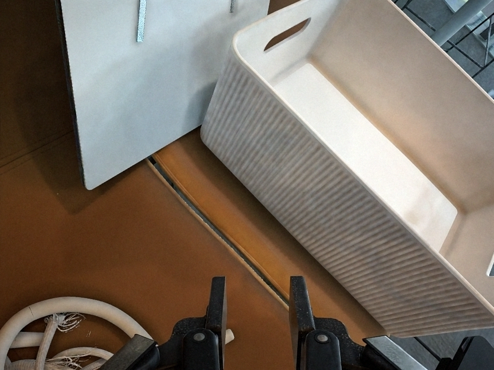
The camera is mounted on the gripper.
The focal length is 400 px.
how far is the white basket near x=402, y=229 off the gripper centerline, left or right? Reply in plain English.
It comes to 14.0 centimeters right.
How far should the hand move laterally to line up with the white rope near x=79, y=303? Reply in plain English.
For the white rope near x=79, y=303: 15.8 centimeters left.
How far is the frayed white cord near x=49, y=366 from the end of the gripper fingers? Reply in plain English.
Looks like 25.7 centimeters.
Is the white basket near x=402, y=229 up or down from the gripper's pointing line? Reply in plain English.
It's down.
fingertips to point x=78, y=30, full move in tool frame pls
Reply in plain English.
The TCP reaches point x=78, y=30 after a tool-frame translation of 12.7 centimeters left, 12.0 centimeters up and 15.5 centimeters forward.
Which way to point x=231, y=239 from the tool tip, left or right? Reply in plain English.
Left, I think.
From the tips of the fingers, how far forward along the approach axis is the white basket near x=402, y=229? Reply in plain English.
17.7 centimeters in the pointing direction.
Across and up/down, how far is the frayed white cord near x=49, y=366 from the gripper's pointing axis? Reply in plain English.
The gripper should go 17.4 centimeters left and 15.1 centimeters down.
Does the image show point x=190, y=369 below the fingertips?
Yes.
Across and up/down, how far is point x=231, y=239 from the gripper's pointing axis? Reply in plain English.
The alignment correction needed for point x=231, y=239 in gripper coordinates is 2.2 centimeters left and 10.1 centimeters down.
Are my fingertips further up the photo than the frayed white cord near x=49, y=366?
Yes.
